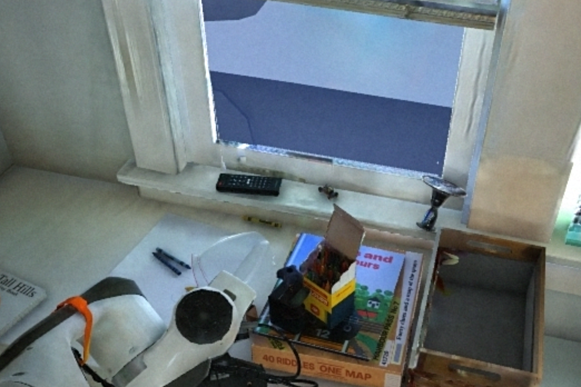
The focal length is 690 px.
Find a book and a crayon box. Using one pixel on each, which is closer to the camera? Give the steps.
Book: pixel (18, 293), depth ≈ 126.0 cm
Crayon box: pixel (336, 306), depth ≈ 111.4 cm
Compare the depths: 111.4 < 126.0
Closer: crayon box
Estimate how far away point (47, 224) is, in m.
1.430
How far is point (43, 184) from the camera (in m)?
1.532
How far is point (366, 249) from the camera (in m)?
1.286
